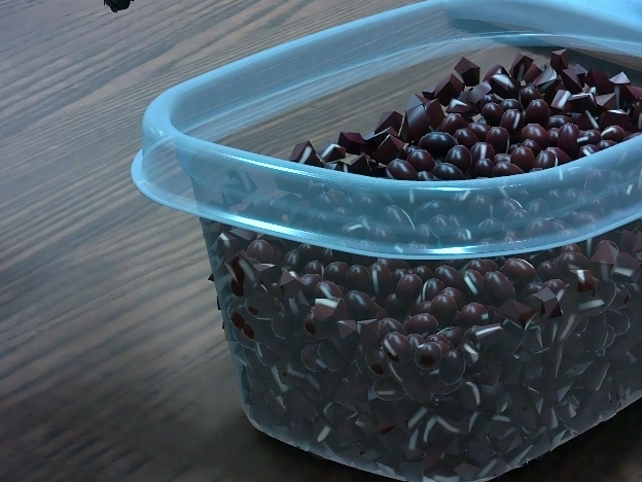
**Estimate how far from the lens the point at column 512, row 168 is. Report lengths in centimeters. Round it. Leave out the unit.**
51

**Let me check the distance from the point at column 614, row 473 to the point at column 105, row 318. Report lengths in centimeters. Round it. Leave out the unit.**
16

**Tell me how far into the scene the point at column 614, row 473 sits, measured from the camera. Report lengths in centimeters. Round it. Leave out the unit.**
47

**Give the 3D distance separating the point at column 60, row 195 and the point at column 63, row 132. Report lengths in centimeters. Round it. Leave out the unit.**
7

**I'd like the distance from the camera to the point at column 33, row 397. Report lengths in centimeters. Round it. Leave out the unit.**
52

